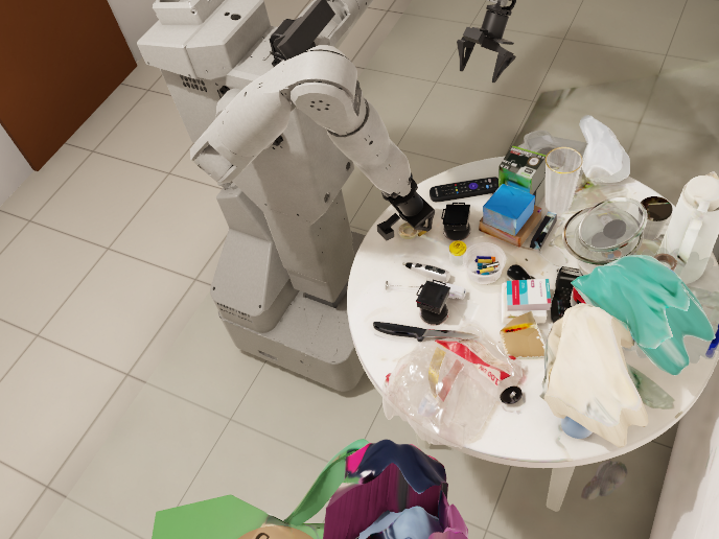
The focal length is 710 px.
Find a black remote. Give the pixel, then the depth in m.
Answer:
(445, 191), 1.890 m

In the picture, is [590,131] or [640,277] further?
[590,131]

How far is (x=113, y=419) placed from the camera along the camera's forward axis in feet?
8.062

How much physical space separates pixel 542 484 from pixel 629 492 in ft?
0.805

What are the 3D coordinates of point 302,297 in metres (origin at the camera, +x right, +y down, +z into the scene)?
(-0.190, 0.093, 2.364)

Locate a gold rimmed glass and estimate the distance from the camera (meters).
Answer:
(560, 178), 1.697 meters

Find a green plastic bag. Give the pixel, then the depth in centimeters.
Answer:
(645, 313), 139.0 centimeters

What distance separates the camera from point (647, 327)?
54.59 inches

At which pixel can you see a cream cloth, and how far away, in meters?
(606, 394), 1.361 meters

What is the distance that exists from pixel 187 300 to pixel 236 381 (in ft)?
1.434

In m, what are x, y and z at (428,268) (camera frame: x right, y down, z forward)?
(0.169, -0.001, 1.729)

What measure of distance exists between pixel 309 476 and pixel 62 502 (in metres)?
0.827

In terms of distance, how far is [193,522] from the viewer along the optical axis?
1770 mm

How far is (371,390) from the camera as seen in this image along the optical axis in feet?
7.850

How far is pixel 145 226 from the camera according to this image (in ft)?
9.827

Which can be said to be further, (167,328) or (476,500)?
(167,328)

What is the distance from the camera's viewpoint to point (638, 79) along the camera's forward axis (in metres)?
3.119

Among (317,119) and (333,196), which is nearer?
(317,119)

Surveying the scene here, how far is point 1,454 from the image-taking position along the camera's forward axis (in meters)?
2.431

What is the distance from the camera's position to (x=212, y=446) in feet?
7.694

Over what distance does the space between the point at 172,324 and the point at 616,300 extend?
1738 millimetres
